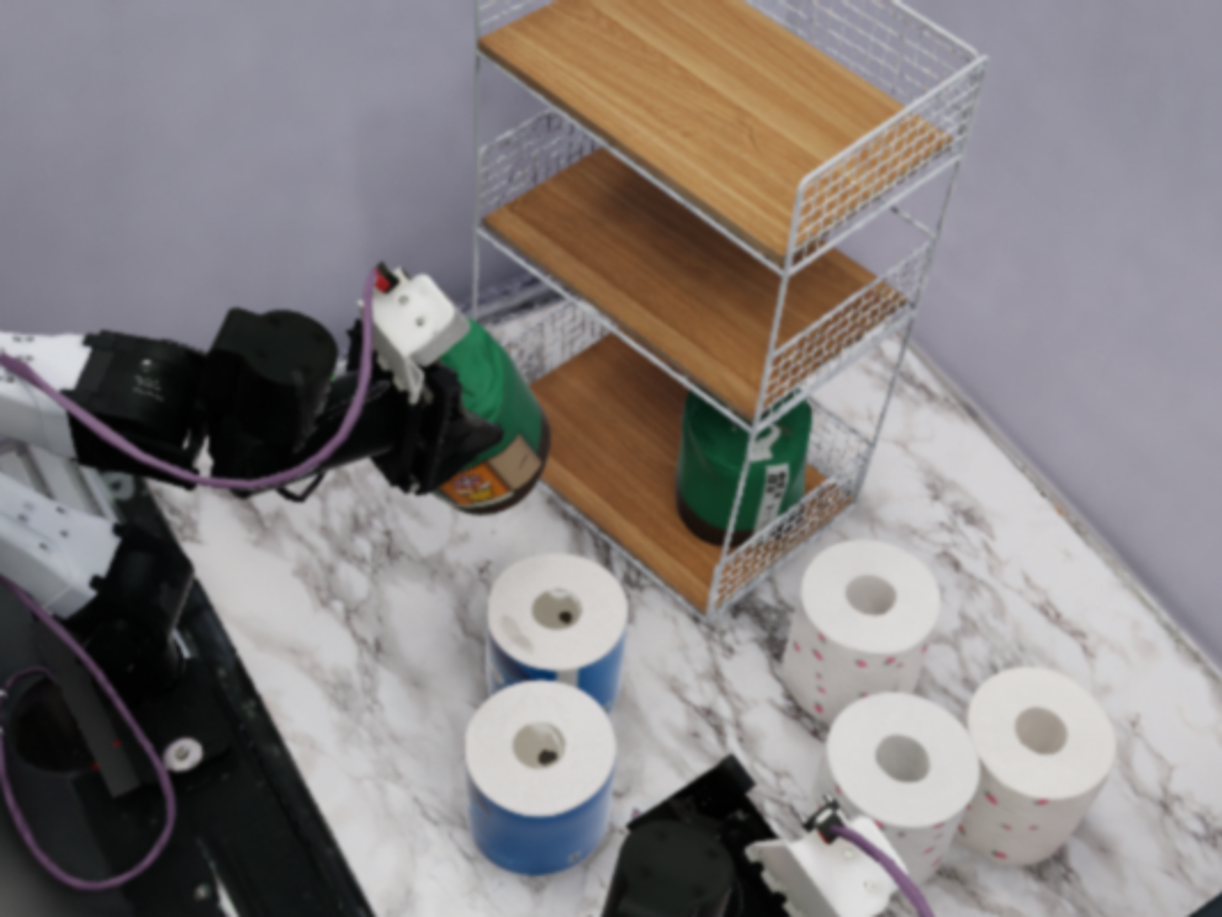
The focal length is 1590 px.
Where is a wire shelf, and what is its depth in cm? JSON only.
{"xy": [778, 134], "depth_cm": 109.7}
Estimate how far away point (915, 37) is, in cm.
139.6
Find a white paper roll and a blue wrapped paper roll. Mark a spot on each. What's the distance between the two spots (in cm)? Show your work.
White paper roll: at (1064, 766), depth ≈ 116.6 cm
Blue wrapped paper roll: at (555, 808), depth ≈ 111.9 cm
Gap in the image plane ≈ 37.0 cm
Depth gap = 116.6 - 111.9 = 4.7 cm
Total distance = √(gap in the image plane² + depth gap²) = √(37.0² + 4.7²) = 37.3 cm
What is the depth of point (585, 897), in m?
1.192
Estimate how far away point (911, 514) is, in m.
1.442
